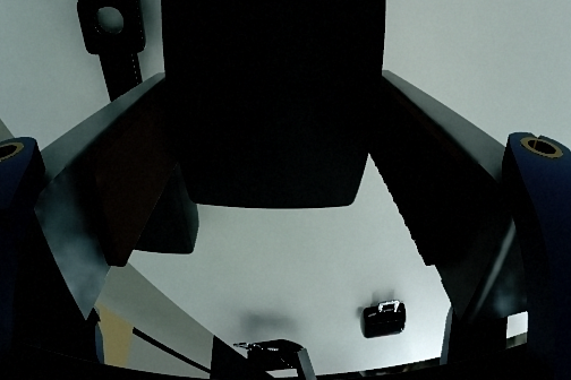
In the wrist camera frame, the gripper points at the black buckle located at (269, 355) by going down.
The black buckle located at (269, 355) appears at a camera distance of thirteen inches.
